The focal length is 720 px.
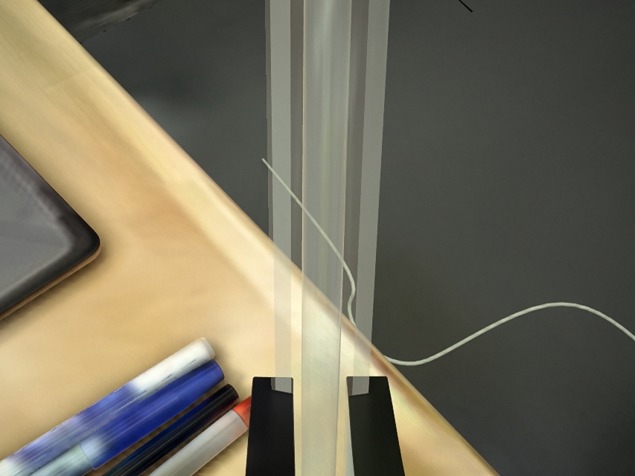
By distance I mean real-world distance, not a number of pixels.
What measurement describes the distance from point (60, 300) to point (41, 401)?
4.9 centimetres

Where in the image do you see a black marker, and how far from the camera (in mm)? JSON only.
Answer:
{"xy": [159, 445], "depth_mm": 274}

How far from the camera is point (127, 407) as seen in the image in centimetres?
28.3

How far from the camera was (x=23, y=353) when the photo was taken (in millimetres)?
303

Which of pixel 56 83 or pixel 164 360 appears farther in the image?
pixel 56 83

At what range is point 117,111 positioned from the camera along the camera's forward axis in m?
0.391

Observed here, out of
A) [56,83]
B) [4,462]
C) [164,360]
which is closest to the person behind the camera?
[4,462]

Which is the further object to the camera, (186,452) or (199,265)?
(199,265)

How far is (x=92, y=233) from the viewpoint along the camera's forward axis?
33.0 cm

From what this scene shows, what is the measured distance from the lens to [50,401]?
0.955 ft

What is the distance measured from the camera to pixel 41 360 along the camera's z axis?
11.87 inches

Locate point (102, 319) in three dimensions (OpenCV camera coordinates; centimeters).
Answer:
(-9.5, 3.6, 31.5)

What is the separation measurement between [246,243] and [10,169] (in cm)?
12.1

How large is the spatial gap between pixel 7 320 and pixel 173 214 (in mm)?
89

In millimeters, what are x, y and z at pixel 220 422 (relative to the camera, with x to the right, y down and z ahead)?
(-38, 72, 279)

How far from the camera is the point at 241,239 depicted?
0.344 m

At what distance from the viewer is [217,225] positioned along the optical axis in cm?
34.8

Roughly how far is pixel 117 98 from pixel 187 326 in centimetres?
15.3
